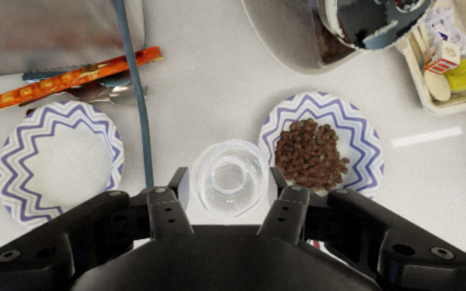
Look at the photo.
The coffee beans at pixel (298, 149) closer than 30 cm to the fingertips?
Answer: yes
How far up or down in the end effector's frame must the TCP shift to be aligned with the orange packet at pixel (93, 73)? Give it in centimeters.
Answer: 7 up
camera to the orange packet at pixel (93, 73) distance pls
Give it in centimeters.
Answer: 38
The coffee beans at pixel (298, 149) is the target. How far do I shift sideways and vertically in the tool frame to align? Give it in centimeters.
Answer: 8 right, 3 down
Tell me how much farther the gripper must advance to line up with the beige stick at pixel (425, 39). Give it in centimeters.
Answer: 26
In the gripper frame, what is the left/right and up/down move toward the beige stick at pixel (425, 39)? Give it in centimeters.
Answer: 26 right, 11 up
